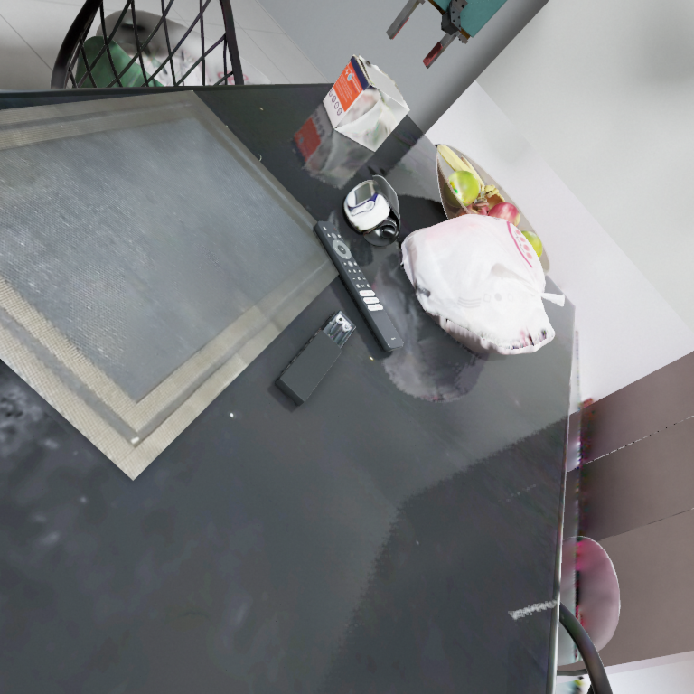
Which has the larger depth value, the white plastic bag at x=494, y=263 or the grey placemat at x=124, y=327?
The white plastic bag is more distant.
Range to the open cardboard box at x=379, y=99?
It's roughly 93.0cm from the lens.
Is the small black box at x=306, y=361 less than 89cm from the camera? Write 1 for yes and 0 for no.
1
How do the large remote at x=348, y=263 and the black wire chair at x=87, y=20 compare, which is closer to the camera?
the large remote
Checking: how far is point x=229, y=173 from my camera right now?
I'd say 64.7cm.
please estimate depth for point x=384, y=666
Close to 41.0cm.
If you measured from the camera, would point x=408, y=141 or point x=305, y=438 be closer?
The nearer one is point x=305, y=438.
Of point x=528, y=576 and point x=252, y=379, which is a longer way from the camera?
It's point x=528, y=576.
